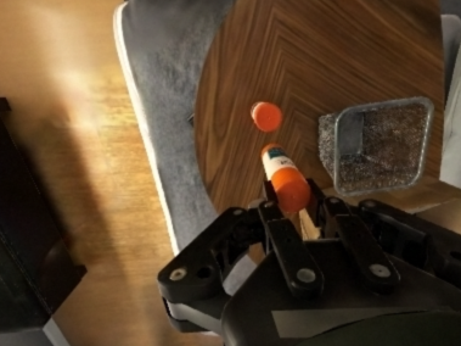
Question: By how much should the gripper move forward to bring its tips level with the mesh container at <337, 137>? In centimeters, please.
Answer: Measured along the approach axis, the fingertips are short of the mesh container at <337, 137> by 6.3cm.

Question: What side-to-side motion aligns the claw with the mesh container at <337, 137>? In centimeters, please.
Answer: With respect to the gripper tips, the lateral displacement of the mesh container at <337, 137> is 6.2cm right.

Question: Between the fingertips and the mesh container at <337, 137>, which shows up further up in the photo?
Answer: In the photo, the mesh container at <337, 137> appears further up.

